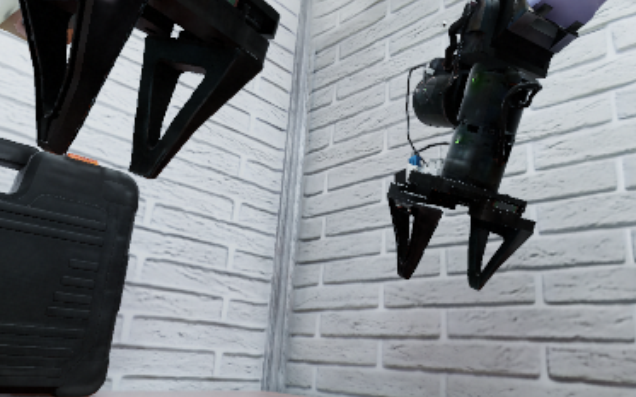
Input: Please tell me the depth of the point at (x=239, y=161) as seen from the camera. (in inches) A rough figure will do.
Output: 41 inches.
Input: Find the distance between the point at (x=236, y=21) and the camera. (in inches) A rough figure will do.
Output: 10 inches.
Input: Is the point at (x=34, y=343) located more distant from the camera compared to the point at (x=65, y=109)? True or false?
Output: True.
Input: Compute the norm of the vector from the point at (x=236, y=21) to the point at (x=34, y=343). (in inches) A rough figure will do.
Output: 19 inches.
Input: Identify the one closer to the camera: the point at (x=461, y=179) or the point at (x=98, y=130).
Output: The point at (x=461, y=179).
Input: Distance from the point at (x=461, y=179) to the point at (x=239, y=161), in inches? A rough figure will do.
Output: 25 inches.
